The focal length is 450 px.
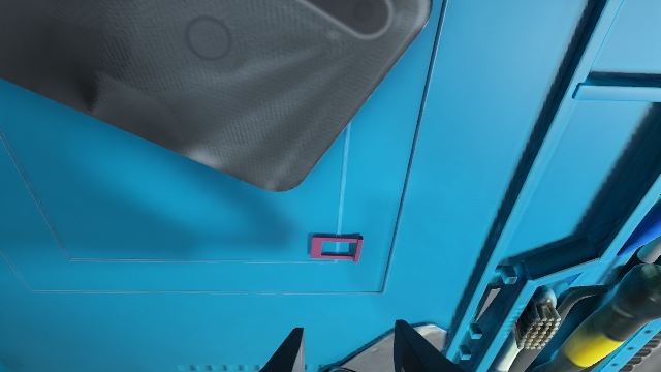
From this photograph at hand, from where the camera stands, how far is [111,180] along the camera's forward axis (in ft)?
0.476

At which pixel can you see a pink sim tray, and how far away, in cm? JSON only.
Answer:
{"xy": [316, 248], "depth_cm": 16.7}

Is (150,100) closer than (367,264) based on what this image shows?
Yes

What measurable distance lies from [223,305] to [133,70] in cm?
11.7

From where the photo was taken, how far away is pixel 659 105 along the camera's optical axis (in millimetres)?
132

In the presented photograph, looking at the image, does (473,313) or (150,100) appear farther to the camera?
(473,313)

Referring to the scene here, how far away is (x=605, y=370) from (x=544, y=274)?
10.2cm

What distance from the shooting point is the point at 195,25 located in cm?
10.3

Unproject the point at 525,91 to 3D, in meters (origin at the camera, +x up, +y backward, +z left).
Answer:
(0.027, -0.127, -0.055)

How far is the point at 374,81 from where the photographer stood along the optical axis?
114mm

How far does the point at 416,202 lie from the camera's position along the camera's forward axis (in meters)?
0.156

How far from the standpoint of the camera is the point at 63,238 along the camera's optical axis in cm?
16.3

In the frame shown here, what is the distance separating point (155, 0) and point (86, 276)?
0.125 meters

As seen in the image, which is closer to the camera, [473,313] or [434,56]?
[434,56]

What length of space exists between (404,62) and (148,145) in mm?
80

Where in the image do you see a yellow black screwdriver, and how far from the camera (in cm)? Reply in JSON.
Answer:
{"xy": [611, 327], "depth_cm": 18.4}

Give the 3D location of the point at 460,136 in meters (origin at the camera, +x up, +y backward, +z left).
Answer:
(0.015, -0.138, -0.040)

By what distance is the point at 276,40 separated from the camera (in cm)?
10.6

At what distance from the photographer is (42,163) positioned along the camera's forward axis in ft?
0.458
